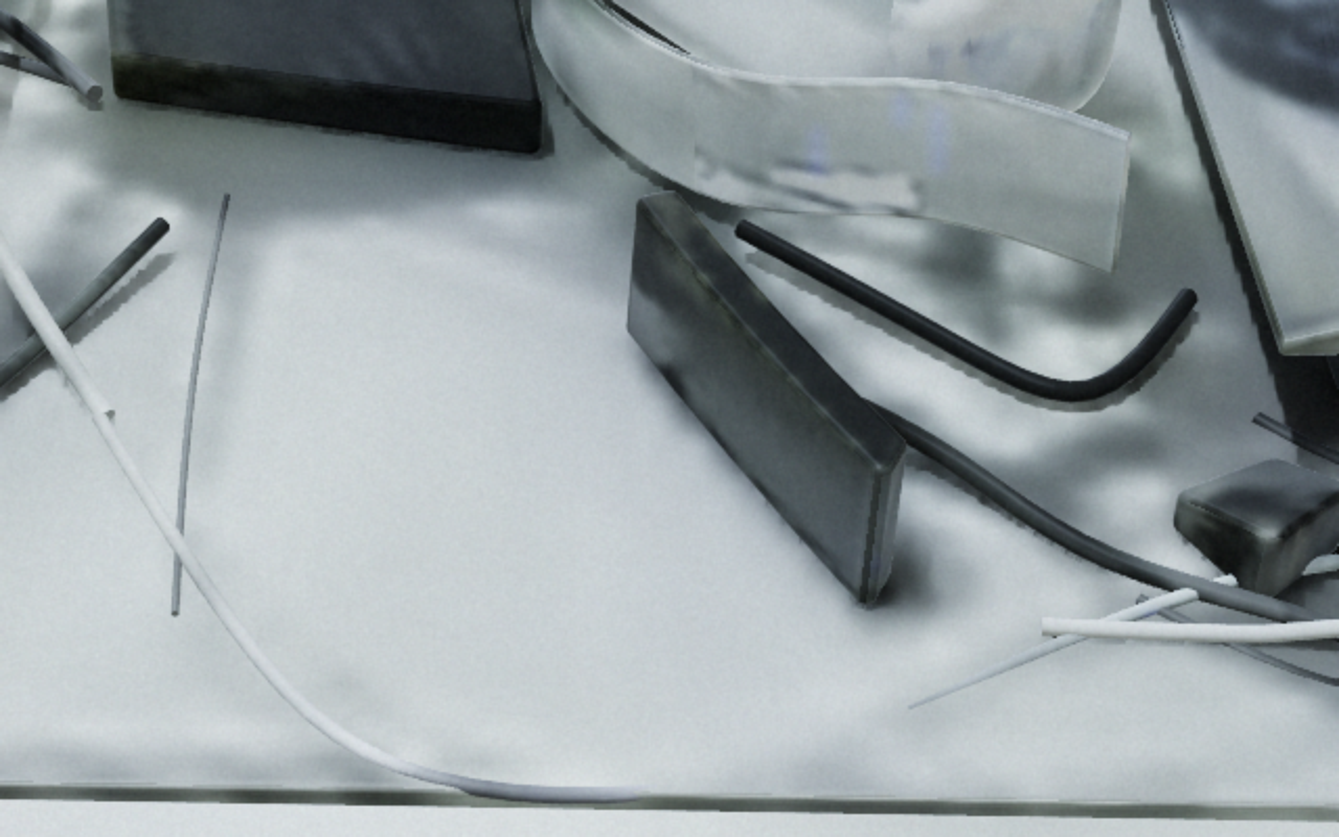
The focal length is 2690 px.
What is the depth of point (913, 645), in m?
0.648
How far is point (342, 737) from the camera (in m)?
0.615
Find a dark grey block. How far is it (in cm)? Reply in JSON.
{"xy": [1258, 536], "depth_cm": 65.4}
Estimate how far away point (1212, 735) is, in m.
0.628
